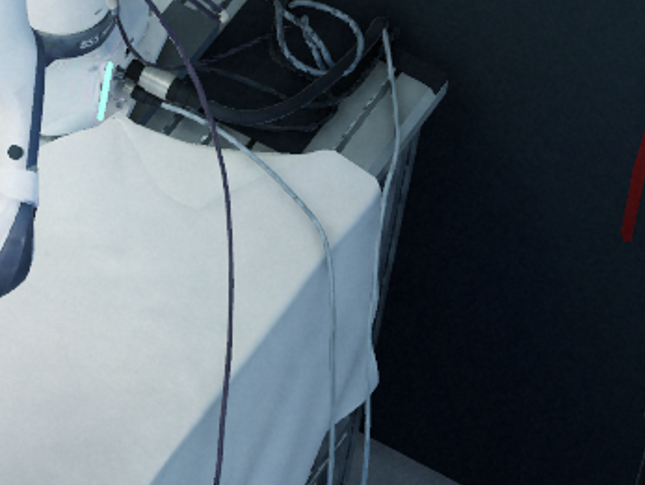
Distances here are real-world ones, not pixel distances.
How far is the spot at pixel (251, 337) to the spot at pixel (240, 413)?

~0.1 m.

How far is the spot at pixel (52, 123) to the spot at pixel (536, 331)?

~0.7 m.

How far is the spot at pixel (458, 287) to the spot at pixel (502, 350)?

~0.1 m.

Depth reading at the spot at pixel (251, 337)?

~4.6 m.

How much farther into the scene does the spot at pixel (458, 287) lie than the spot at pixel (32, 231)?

~0.9 m.

